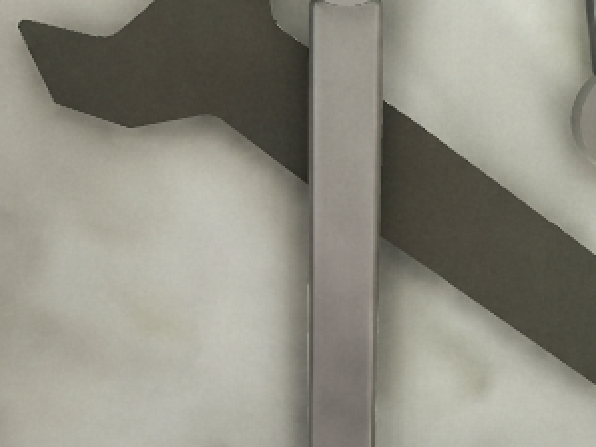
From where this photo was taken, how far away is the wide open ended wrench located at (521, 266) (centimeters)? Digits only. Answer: 14.3
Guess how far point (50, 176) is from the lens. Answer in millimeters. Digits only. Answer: 149
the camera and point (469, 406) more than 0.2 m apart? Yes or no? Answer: no
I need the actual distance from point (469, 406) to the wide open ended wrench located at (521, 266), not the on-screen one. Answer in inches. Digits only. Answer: 1.1
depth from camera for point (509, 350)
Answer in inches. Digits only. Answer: 5.9
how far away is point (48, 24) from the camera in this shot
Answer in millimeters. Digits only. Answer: 139
